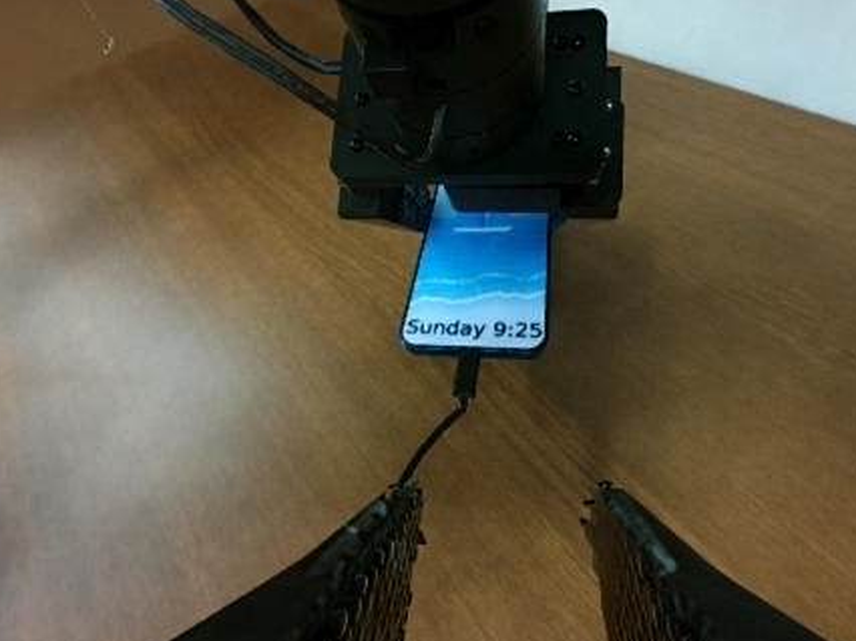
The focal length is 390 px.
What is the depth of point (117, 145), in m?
0.461
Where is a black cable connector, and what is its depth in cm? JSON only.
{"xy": [463, 380], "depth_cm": 18.3}
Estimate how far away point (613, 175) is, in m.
0.158
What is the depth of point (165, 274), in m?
0.332
